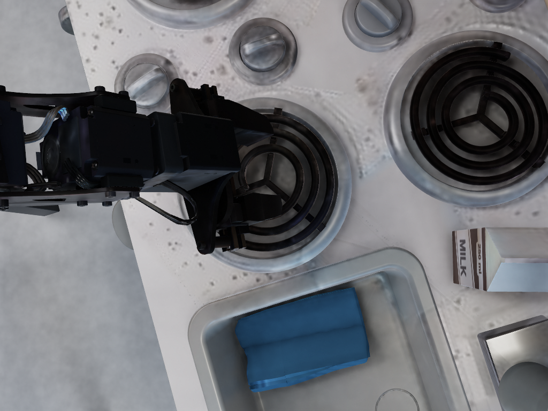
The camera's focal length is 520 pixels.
Give the depth of the spot at pixel x=84, y=210 relative to the camera.
=> 103.5 cm
Depth reading at the stove knob at x=144, y=80?
=> 39.7 cm
Find the difference in distance from the camera, the spot at pixel x=7, y=303 versus the blue folded cloth at x=277, y=347.
=> 58.7 cm
Find the depth of the spot at pixel x=9, y=23.
=> 107.7 cm
distance from camera to the spot at pixel x=456, y=223?
=> 39.4 cm
How far away from the viewer does the spot at pixel x=196, y=290 sit?
=> 40.2 cm
I want to know how far the spot at pixel x=338, y=229 is from the camera.
=> 39.1 cm
